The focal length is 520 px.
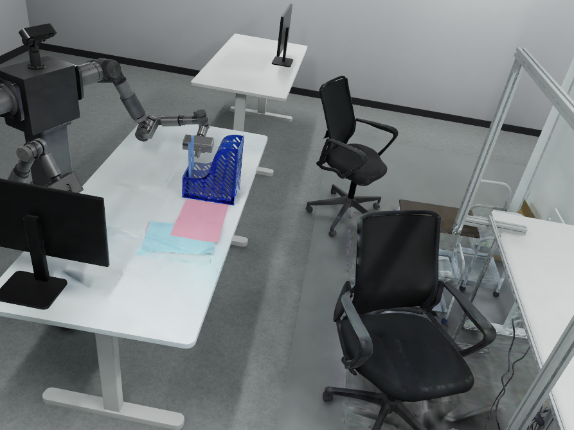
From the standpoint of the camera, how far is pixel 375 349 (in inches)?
88.03

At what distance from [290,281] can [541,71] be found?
1928 millimetres

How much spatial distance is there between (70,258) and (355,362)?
1177mm

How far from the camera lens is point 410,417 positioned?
96.00 inches

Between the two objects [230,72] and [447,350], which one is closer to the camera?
[447,350]

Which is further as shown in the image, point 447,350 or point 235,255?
point 235,255

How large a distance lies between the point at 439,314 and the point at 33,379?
2.244m

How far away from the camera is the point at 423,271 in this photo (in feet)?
7.705

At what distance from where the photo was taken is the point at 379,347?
2.248 m

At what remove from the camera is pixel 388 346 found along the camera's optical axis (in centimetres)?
226.0

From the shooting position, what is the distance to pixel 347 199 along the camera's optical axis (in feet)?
13.038

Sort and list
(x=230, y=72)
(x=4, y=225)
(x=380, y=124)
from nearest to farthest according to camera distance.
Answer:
(x=4, y=225)
(x=380, y=124)
(x=230, y=72)

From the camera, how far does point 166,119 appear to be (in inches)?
112.51

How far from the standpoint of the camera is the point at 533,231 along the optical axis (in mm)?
2781

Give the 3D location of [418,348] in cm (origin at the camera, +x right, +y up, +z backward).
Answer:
(57.9, -58.9, -226.9)

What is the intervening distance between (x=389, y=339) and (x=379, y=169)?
5.332 ft

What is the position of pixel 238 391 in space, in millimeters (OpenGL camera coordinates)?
(-245, -886, -2599)
